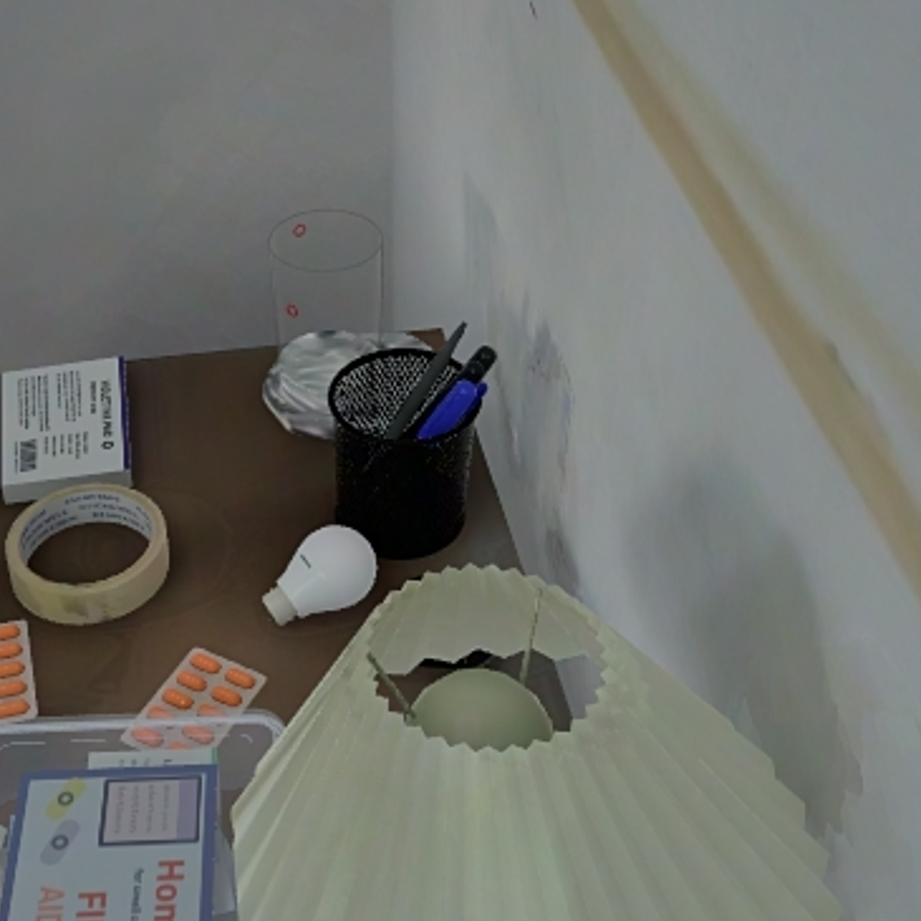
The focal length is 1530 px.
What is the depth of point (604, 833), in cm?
47.2
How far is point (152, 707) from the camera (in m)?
0.799
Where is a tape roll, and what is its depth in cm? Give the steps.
Location: (84, 604)
Edges: (10, 569), (165, 538)
Apparent span = sqrt((165 - 10)^2 + (569 - 538)^2) = 158 px
Real span ≈ 8.9 cm
Depth = focal length * real span / apparent span = 1530 * 8.9 / 158 = 86.2 cm
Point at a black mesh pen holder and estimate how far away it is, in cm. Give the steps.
Location: (425, 523)
Edges: (404, 348), (404, 559)
Apparent span = 559 - 348 = 211 px
Real span ≈ 12.4 cm
Depth = focal length * real span / apparent span = 1530 * 12.4 / 211 = 89.9 cm
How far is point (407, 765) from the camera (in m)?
0.475
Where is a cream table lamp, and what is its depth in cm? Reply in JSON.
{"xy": [657, 912], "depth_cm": 47.4}
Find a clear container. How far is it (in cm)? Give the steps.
Location: (319, 266)
Edges: (275, 310), (381, 310)
Apparent span = 381 - 275 = 106 px
Real span ≈ 6.6 cm
Depth = focal length * real span / apparent span = 1530 * 6.6 / 106 = 95.3 cm
